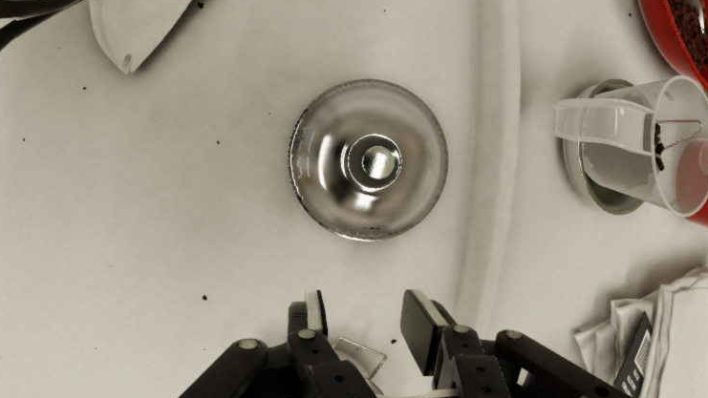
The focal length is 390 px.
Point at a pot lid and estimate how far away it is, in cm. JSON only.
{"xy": [336, 151], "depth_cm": 20.7}
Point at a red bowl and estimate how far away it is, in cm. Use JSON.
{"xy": [680, 61], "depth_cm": 16.6}
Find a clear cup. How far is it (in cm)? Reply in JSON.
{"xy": [610, 152], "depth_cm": 17.7}
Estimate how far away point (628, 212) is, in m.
0.209
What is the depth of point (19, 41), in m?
0.193
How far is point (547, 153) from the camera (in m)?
0.223
